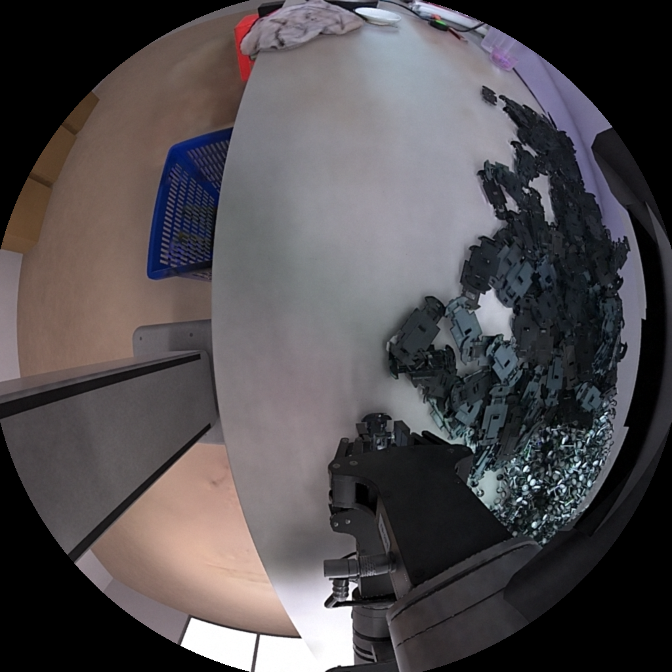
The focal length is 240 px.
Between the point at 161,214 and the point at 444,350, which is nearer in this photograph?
the point at 444,350

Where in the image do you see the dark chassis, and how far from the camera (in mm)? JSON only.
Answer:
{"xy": [416, 318], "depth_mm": 195}

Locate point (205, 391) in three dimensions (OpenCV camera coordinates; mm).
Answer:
(-354, 150, 568)

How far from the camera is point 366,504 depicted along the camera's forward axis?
105mm

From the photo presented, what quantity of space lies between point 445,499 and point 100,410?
40.7cm

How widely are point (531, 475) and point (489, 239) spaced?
0.301 meters

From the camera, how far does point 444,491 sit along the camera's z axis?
0.085 meters

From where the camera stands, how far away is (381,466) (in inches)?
4.51

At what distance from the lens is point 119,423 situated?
246mm

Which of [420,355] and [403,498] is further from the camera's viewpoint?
[420,355]

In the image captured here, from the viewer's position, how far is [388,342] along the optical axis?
19.5cm

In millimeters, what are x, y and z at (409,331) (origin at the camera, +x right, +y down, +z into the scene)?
(61, -4, 193)

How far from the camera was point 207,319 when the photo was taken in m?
0.622

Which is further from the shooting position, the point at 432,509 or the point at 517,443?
the point at 517,443

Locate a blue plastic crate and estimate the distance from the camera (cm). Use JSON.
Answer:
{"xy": [176, 152], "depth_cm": 50.0}

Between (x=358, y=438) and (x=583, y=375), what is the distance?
26.3 centimetres

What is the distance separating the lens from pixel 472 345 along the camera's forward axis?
196mm

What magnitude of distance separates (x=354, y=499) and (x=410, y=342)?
128 millimetres

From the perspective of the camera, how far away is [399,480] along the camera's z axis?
0.100 meters
